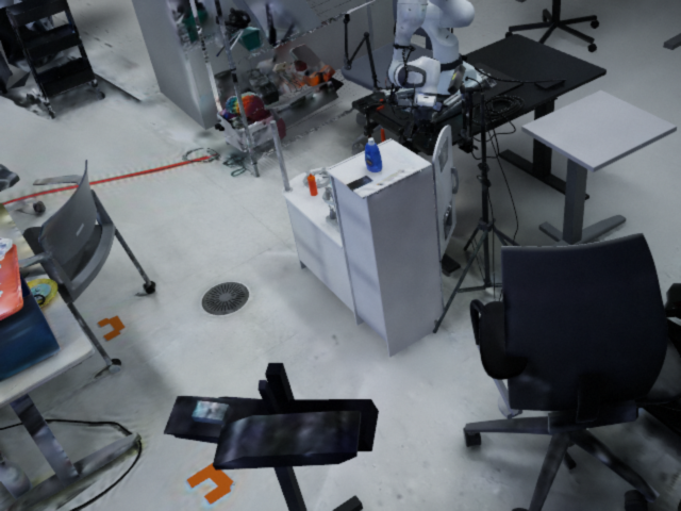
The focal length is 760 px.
estimated depth of the toy cabinet door at column 445, row 208 = 3.01 metres
sensor-to-spot at pixel column 559, row 325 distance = 2.03 metres
the blue bottle at column 371, row 164 camera distance = 2.75 metres
the office chair at column 579, row 367 camera depth = 2.14 metres
real distance the office chair at column 579, row 367 to the blue bottle at column 371, row 164 = 1.05 metres
the spot at pixel column 278, row 376 depth value = 1.96 metres
the spot at pixel column 457, row 125 range from camera = 3.20 metres
the spot at pixel column 312, row 212 depth estimate = 3.29 metres
